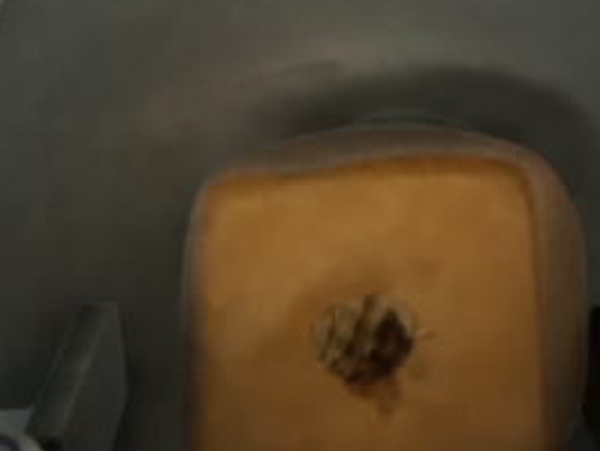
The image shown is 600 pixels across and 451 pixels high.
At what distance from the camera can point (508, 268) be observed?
0.465 ft

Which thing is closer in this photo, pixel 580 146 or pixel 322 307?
pixel 322 307

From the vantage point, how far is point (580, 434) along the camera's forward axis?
17.9 cm

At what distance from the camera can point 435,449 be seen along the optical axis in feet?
0.460

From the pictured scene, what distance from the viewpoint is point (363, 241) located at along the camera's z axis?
5.55 inches

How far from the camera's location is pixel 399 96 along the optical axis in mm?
189

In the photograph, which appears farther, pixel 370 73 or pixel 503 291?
pixel 370 73

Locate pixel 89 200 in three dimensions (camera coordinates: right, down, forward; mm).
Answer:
(-40, -5, 175)

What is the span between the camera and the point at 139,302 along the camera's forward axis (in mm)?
185

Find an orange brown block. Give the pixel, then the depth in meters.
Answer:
(463,273), 0.141 meters

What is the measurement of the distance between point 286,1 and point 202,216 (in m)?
0.048

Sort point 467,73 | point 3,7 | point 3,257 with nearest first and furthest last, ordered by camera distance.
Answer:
point 3,7, point 3,257, point 467,73

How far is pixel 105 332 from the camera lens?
154mm

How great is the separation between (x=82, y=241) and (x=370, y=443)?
2.75 inches

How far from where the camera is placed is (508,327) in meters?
0.141

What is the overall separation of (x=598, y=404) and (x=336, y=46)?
0.275 feet

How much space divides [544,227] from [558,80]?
43 millimetres

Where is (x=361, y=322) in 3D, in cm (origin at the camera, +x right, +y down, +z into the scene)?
(1.0, 1.5, 14.3)
